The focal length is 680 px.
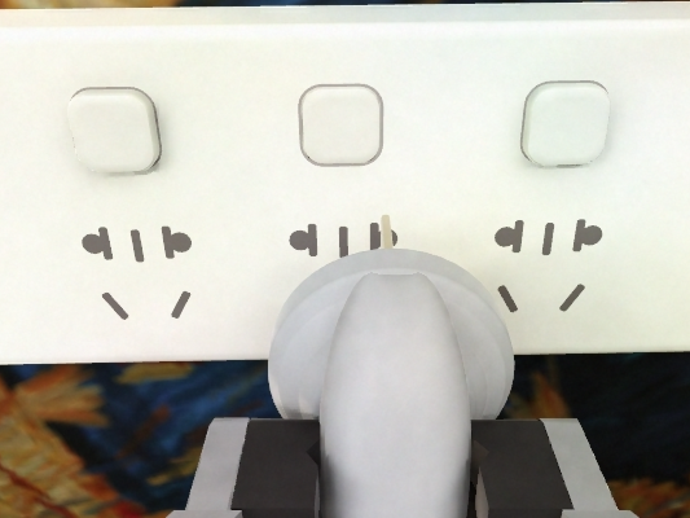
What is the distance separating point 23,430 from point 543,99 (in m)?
0.169

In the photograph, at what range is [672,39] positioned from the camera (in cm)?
12.0

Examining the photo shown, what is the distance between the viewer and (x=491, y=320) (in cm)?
9.2

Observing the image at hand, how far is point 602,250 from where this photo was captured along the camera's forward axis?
0.140 metres

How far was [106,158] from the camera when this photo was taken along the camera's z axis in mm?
126

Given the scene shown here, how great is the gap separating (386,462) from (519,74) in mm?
76

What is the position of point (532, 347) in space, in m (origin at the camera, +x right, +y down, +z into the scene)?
(0.042, 0.020, 0.151)

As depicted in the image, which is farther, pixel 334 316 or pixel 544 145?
pixel 544 145

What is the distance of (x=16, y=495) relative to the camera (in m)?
0.210

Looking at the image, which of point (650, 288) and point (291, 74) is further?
point (650, 288)

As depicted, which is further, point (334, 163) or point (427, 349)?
point (334, 163)

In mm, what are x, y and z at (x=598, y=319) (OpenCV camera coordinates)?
(56, 13, 148)

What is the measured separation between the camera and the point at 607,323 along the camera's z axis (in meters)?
0.148

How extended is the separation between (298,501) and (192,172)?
0.244ft

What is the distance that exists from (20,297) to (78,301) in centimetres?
1.2

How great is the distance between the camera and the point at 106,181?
0.434ft

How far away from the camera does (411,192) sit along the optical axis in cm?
13.3

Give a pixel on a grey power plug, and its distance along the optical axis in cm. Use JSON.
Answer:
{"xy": [374, 360], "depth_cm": 8.2}
